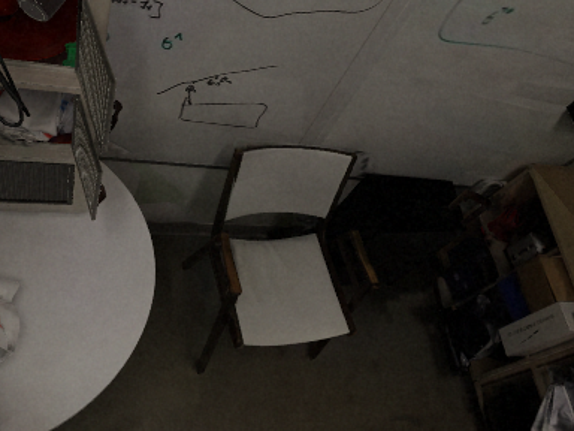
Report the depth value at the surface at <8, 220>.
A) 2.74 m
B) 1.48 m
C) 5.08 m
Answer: B
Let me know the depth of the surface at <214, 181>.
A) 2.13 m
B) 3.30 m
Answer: A
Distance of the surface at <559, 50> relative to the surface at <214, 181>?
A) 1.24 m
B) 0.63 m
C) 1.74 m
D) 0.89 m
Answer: A
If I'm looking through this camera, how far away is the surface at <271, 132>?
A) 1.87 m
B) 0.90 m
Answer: A
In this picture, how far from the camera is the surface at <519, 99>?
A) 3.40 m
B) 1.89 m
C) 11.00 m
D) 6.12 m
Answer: B
